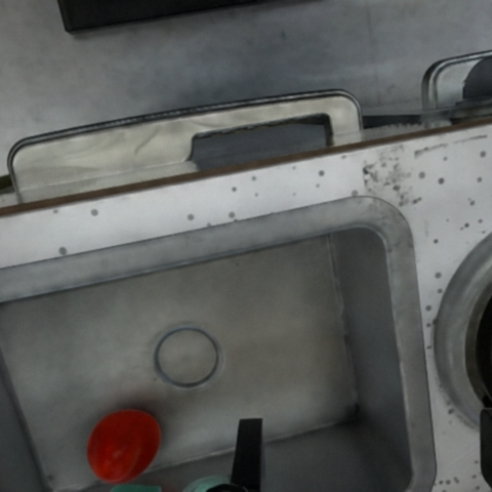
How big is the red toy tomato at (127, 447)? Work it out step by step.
Physical size ≈ 4.1 cm
Opposite edges: (92, 430), (152, 460)
Apparent size = sqrt((152 - 92)^2 + (460 - 430)^2) = 67 px
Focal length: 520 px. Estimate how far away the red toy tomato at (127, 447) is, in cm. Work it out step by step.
Depth = focal length * physical size / apparent size = 520 * 4.1 / 67 = 31.8 cm
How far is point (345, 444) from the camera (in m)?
0.335
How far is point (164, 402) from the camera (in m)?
0.329
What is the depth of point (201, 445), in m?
0.341
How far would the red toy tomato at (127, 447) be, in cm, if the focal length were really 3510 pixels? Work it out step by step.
Depth = focal length * physical size / apparent size = 3510 * 4.1 / 67 = 214.8 cm
